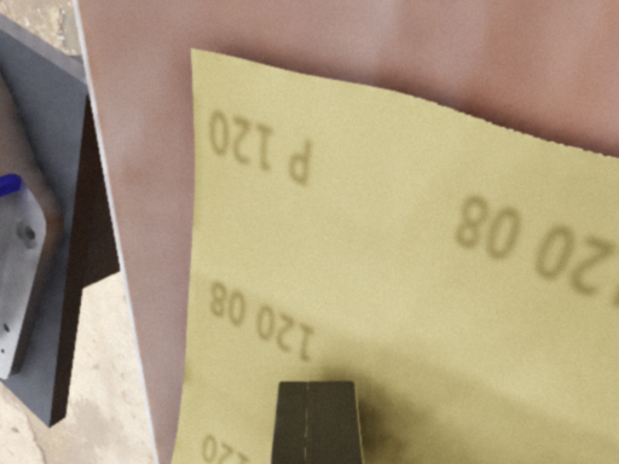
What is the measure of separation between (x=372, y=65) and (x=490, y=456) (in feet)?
0.207

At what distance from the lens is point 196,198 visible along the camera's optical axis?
99mm

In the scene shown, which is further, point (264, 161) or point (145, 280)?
point (145, 280)

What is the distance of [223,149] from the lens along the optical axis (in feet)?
0.299

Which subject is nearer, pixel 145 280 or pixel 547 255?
pixel 547 255

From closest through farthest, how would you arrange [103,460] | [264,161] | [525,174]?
[525,174] → [264,161] → [103,460]

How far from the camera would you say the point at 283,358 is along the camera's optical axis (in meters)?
0.102

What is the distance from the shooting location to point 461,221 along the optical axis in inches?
2.91

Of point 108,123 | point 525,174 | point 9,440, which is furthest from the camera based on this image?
point 9,440

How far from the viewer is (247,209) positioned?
94 mm

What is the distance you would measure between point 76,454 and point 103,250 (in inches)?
43.17

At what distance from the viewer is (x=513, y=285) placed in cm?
7.3

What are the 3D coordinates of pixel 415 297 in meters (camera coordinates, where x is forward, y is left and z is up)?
(0.082, -0.016, -0.010)

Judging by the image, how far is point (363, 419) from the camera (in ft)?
0.316

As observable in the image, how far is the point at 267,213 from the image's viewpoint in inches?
3.63

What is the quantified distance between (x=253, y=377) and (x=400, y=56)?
6.9 centimetres

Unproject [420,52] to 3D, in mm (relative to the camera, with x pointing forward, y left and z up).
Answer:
(71, -15, 24)

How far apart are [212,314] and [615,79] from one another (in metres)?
0.080

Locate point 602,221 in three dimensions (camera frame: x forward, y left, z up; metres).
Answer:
(0.064, -0.035, 0.001)

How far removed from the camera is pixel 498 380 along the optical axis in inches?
3.12

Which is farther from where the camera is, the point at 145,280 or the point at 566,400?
the point at 145,280

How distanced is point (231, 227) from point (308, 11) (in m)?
0.040

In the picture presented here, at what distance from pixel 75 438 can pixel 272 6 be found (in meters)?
1.359
